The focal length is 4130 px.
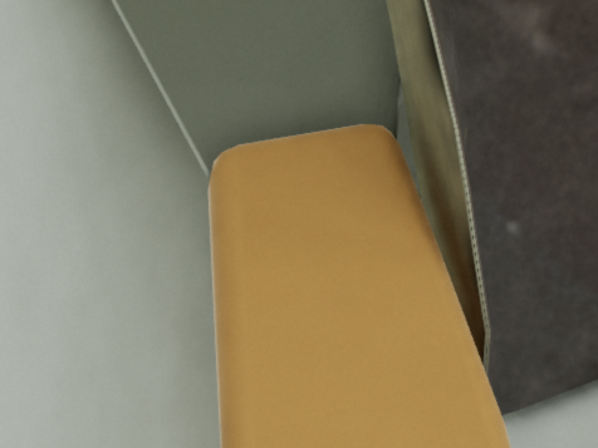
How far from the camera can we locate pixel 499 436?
0.410 metres

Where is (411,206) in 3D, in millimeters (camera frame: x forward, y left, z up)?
(438, -12, 2)

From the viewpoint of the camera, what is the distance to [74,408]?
1.677ft

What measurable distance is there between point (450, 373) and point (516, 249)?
0.288 ft

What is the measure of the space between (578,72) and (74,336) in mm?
71

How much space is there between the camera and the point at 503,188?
502 mm

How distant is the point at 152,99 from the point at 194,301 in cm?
2.7

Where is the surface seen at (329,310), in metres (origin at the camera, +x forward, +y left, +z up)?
(0.427, -0.003, -0.009)

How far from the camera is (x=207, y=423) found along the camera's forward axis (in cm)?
51.0

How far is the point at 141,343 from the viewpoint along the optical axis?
513mm

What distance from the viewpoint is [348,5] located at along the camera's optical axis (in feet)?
1.567

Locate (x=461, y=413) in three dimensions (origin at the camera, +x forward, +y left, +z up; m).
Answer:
(0.413, -0.016, -0.019)

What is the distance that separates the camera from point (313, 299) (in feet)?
1.405

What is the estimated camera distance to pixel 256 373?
420 mm

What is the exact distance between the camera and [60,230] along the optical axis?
517mm
